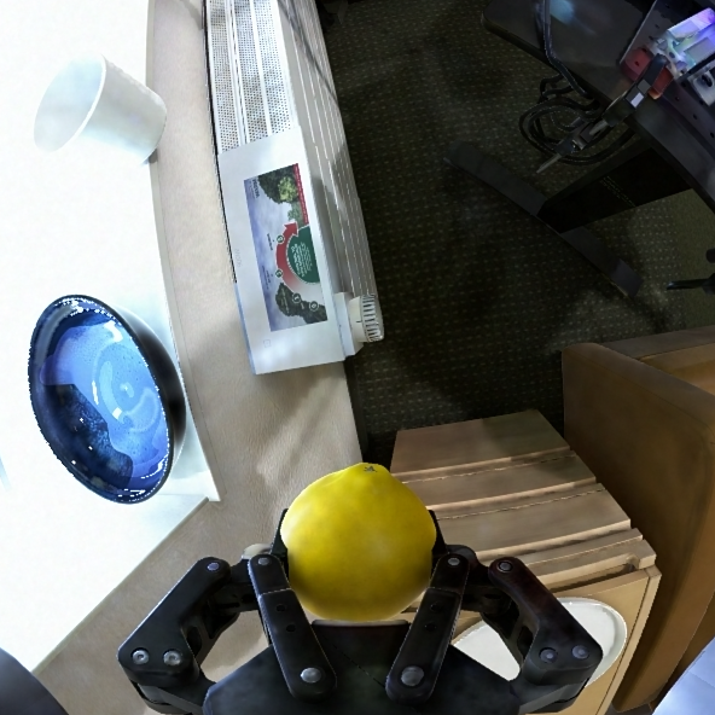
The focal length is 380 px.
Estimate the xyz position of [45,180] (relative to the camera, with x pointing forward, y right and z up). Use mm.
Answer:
(311, -366, 210)

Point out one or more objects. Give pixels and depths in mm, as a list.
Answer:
- blue bowl (99, 383): 323 mm
- white mug (129, 131): 229 mm
- dark cord (546, 21): 223 mm
- yellow lemon (362, 509): 131 mm

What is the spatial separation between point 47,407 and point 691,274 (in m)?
1.516

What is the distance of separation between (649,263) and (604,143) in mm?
379

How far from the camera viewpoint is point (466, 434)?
2.906 feet

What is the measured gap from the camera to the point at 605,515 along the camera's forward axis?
17.58 inches

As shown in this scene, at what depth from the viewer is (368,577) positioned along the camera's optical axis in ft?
0.395

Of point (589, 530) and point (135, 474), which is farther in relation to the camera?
point (589, 530)

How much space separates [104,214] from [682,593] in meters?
0.896

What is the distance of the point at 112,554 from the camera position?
0.784 feet

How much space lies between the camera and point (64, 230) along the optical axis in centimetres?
31.6

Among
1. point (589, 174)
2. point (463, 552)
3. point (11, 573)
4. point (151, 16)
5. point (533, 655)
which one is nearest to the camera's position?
point (533, 655)

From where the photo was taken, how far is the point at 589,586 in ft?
1.149

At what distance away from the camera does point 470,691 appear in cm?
6.9

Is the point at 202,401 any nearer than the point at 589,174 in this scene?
Yes

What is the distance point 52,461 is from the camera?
15.10 inches

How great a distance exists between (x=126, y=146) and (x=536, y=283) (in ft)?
3.221

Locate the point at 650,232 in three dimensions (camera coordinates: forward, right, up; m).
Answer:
(0.860, 0.864, 0.373)
